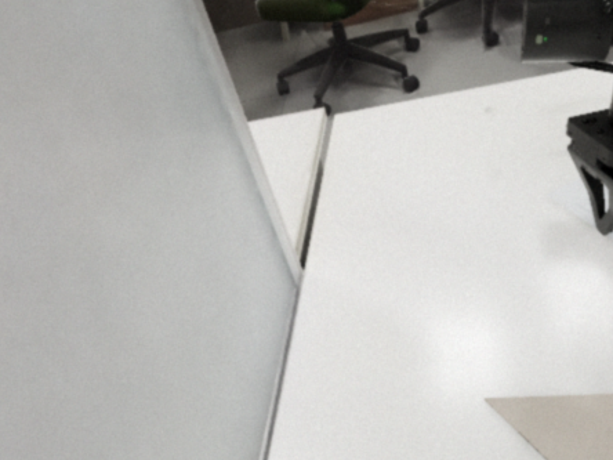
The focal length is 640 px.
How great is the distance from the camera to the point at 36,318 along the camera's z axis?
28.1 centimetres

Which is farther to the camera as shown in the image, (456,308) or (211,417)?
(456,308)

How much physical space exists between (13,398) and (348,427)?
12.11 inches

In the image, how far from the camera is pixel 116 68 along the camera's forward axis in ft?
1.240

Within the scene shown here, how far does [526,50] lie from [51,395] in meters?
0.393

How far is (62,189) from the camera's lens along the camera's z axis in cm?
31.2

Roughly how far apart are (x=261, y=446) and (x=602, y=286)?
321mm

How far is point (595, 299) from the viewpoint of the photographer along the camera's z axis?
21.52 inches

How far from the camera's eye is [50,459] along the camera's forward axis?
10.90 inches

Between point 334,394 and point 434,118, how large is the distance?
45.1cm

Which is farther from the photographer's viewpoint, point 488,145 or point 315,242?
point 488,145

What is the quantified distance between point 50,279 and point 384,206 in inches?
19.16

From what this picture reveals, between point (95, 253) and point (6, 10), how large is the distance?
12.3 cm

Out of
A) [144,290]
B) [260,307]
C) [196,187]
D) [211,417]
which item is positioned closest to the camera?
[144,290]

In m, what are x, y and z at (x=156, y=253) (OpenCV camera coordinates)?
(-0.093, 0.015, 0.393)

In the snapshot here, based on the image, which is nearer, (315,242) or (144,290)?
(144,290)

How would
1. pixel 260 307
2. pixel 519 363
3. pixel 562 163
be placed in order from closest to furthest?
1. pixel 519 363
2. pixel 260 307
3. pixel 562 163

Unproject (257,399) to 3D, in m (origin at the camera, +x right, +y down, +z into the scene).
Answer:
(-0.040, 0.139, 0.519)

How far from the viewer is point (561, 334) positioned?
1.729 ft

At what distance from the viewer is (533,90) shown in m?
0.842

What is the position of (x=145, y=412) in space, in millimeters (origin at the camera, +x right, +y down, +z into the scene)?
(-91, 103, 356)

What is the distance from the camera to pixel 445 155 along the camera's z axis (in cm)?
77.9

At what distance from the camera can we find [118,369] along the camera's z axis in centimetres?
33.6
